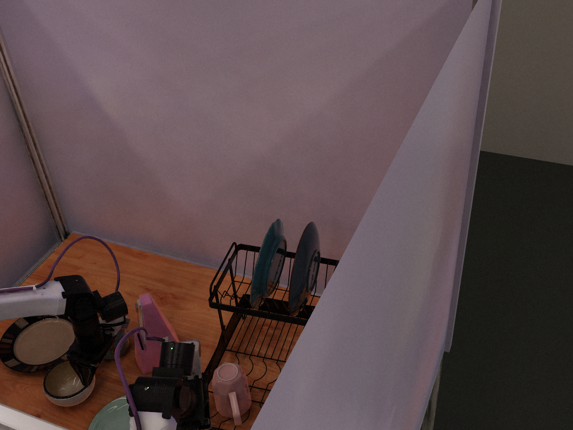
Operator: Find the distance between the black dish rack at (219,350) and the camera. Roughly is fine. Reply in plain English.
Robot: The black dish rack at (219,350) sits about 1.6 metres away.
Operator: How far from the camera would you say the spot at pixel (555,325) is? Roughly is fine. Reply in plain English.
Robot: About 2.7 metres.
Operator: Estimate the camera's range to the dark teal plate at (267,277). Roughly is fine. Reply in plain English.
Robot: About 1.4 metres from the camera.
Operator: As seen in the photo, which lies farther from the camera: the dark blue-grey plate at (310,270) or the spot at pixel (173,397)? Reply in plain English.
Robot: the dark blue-grey plate at (310,270)
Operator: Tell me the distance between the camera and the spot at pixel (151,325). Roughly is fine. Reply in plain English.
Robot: Estimated at 1.6 metres.
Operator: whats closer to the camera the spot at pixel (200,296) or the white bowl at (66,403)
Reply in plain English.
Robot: The white bowl at (66,403) is nearer the lens.
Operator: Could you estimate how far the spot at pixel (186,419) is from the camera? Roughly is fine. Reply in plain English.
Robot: Roughly 1.2 metres from the viewpoint.
